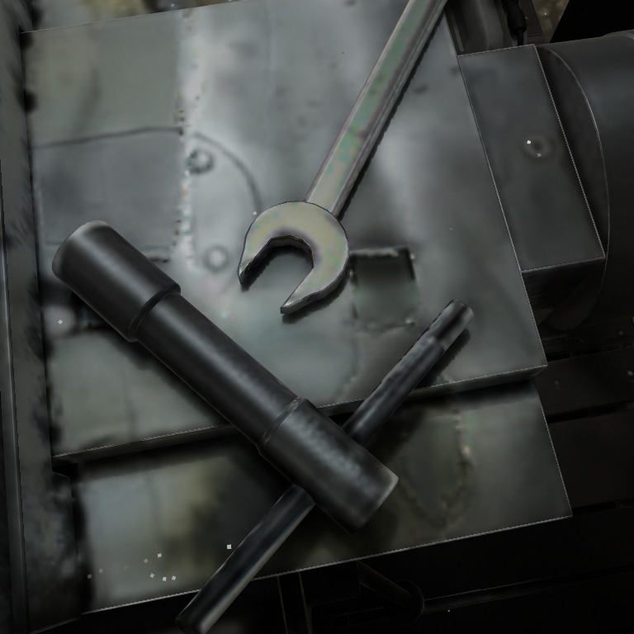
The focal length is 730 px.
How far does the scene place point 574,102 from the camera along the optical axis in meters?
0.220

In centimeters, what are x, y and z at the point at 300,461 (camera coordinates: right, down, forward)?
(-0.4, 3.5, 17.7)

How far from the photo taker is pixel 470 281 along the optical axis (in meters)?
0.209

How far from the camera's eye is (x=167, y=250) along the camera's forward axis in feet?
0.694

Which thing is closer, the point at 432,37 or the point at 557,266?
the point at 557,266

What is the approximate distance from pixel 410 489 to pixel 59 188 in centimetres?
13.6

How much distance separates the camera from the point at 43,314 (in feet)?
0.673

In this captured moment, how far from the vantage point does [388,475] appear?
17.9cm

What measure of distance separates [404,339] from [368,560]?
87.6 centimetres

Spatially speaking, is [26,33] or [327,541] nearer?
[327,541]

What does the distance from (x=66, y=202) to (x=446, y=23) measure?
134 millimetres

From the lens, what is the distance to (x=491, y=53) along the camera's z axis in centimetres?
23.4

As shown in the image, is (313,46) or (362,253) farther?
(313,46)

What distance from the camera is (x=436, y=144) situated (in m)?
0.223

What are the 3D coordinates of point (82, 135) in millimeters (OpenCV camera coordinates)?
(-72, -56, 223)

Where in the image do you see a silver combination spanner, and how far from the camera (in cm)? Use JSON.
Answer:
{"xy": [328, 191], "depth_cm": 21.1}

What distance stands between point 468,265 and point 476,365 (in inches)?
1.18

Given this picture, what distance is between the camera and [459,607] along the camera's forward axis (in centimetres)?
99.5
